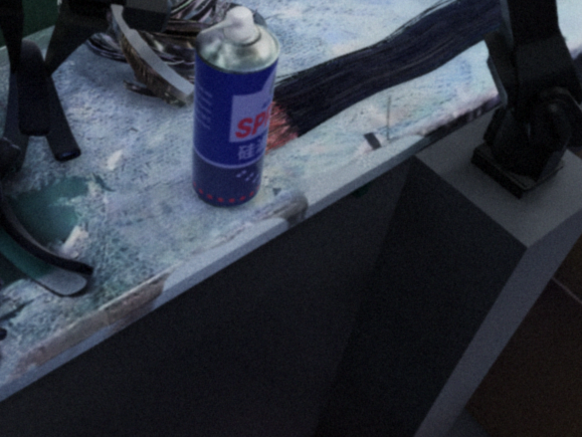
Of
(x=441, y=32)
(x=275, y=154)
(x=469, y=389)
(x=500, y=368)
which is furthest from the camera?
(x=500, y=368)

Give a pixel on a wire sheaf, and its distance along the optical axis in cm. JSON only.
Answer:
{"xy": [297, 113], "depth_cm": 73.9}

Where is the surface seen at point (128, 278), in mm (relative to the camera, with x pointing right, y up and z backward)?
(-137, -50, -609)

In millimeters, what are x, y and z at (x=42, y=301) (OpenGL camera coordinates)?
(-203, -68, -582)

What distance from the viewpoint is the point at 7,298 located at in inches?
22.77

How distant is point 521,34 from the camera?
595mm

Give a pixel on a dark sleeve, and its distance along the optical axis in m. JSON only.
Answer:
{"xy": [29, 91], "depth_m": 0.552}

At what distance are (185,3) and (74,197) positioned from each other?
25.8 centimetres

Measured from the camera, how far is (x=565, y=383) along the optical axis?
1.16m

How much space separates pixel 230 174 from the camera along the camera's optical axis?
63.1 centimetres

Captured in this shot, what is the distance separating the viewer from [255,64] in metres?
0.55

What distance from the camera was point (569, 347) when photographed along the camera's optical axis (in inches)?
43.95

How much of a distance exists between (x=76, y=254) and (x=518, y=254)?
0.40 meters

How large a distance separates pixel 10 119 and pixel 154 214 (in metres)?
0.18

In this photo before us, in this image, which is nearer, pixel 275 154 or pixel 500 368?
pixel 275 154

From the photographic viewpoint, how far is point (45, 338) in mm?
564

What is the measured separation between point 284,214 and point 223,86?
0.16m

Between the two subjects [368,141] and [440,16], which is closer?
[368,141]

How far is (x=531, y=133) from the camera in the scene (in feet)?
2.14
